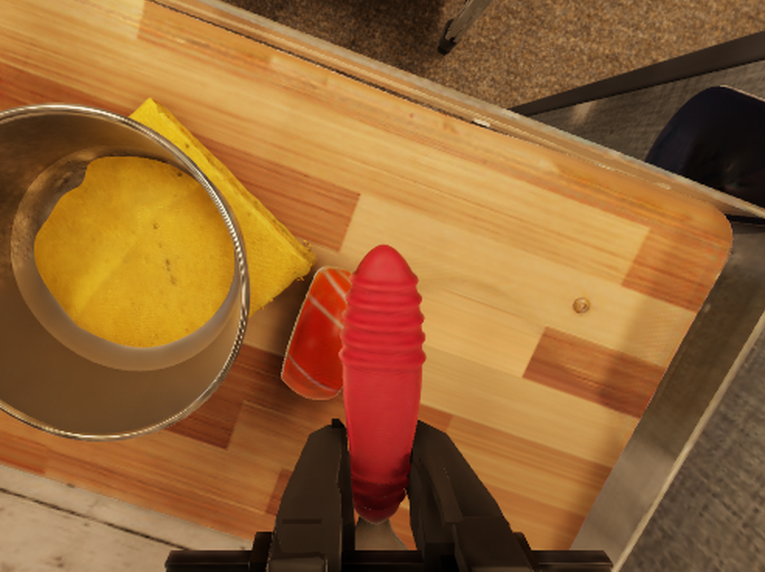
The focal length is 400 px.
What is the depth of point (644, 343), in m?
0.194
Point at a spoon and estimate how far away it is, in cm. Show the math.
Pixel: (374, 317)
Opposite edges: (344, 397), (420, 397)
Size in the image = 420 - 344 = 76 px
True size ~ 2.1 cm
Distance = focal length * true size / size in the image = 400 * 2.1 / 76 = 11.1 cm
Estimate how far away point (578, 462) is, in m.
0.205
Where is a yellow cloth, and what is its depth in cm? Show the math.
Pixel: (98, 251)
Opposite edges: (66, 193), (212, 317)
Size in the image = sqrt((212 - 66)**2 + (317 - 193)**2) = 192 px
True size ~ 8.4 cm
Distance = focal length * true size / size in the image = 400 * 8.4 / 192 = 17.5 cm
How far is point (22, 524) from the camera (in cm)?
18.6
